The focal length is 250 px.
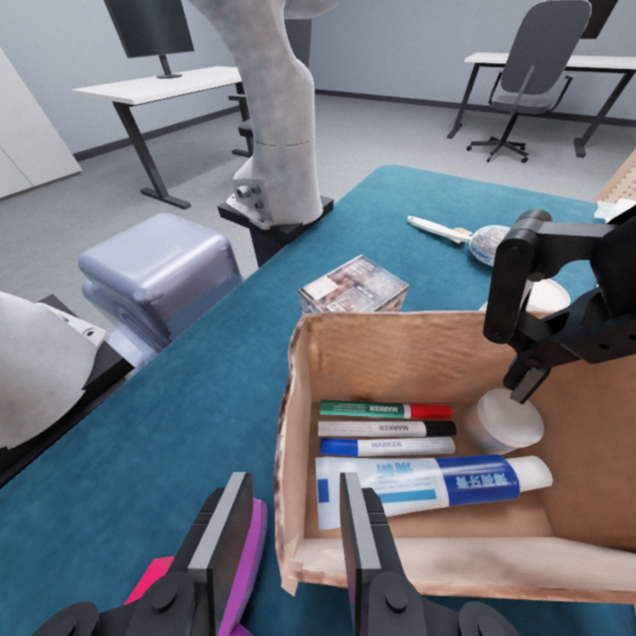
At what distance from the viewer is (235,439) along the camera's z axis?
0.906 feet

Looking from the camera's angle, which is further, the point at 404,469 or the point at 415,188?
the point at 415,188

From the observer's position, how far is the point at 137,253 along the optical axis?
43.9 cm

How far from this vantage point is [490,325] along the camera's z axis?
0.126m

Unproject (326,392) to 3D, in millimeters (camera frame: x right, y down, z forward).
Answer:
(9, 81, 276)

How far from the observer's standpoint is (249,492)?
101 millimetres

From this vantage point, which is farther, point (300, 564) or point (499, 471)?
point (499, 471)

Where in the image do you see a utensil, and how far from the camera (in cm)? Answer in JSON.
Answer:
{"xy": [484, 252], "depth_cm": 42.7}

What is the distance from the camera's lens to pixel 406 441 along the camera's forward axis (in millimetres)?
258

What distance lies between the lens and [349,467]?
0.817ft

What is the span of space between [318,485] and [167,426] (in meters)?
0.179

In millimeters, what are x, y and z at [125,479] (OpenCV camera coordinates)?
(-193, 161, 253)

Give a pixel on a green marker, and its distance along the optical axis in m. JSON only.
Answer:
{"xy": [393, 413], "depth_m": 0.276}

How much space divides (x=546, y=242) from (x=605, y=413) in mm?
183

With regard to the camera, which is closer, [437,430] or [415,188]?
[437,430]

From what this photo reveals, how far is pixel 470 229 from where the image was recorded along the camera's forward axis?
21.01 inches

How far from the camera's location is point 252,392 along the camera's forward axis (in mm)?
309

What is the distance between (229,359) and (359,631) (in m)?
0.301

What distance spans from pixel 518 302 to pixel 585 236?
0.031 m

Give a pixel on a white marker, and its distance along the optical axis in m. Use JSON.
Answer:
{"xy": [413, 445], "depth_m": 0.255}

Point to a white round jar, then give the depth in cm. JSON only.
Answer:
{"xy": [480, 438], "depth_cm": 25.5}
